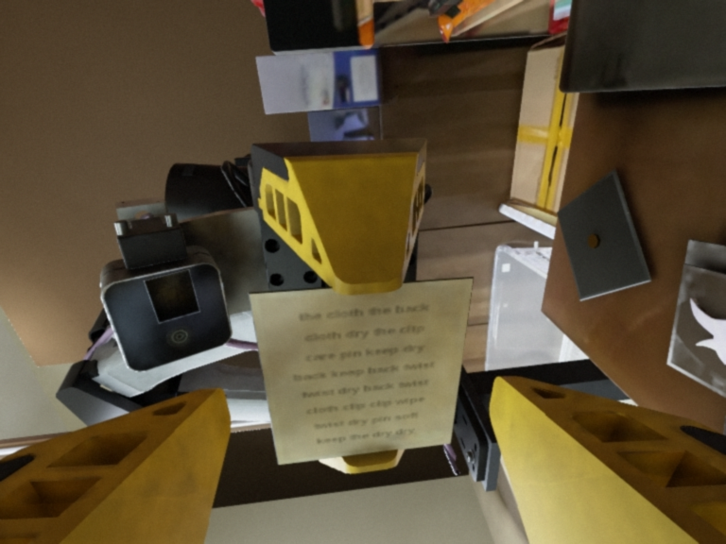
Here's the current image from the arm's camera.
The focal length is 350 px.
1. Does the robot need to move its hand up or down, as its camera sees things, to point at pixel column 662, row 229?
[a] up
[b] down
[a]
2. Which is closer to your fingertips, pixel column 703, row 341 or pixel column 416, row 251?
[a] pixel column 703, row 341
[b] pixel column 416, row 251
[b]
3. For alignment with pixel column 662, row 229, would you move the gripper left or right?
[a] right
[b] left
[a]
4. How far away along the pointing direction is pixel column 662, row 229 from the gripper fingertips?
[a] 67.5 cm
[b] 15.7 cm
[c] 32.6 cm
[d] 7.6 cm
[d]
